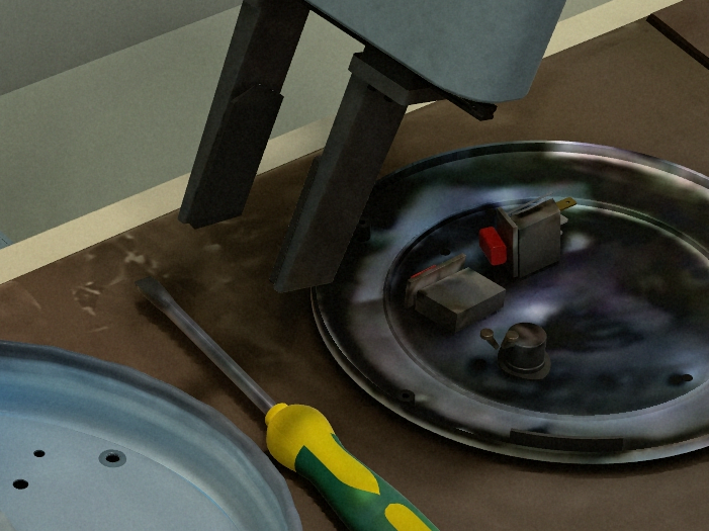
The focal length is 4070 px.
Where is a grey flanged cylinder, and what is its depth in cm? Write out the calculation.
Position in the image: (523, 360)
Edge pixels: (524, 322), (524, 380)
Apparent span = 380 - 322 = 58 px
True span ~ 2.2 cm
Distance = focal length * true span / apparent span = 4070 * 2.2 / 58 = 154.4 cm
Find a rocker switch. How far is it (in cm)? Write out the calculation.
Position in the image: (432, 295)
Edge pixels: (437, 265), (469, 324)
Apparent span = sqrt((469 - 437)**2 + (324 - 265)**2) = 67 px
True span ~ 2.7 cm
Distance = focal length * true span / apparent span = 4070 * 2.7 / 67 = 164.0 cm
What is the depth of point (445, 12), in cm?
137.6
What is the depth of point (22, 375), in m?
1.469
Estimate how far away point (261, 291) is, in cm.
160.9
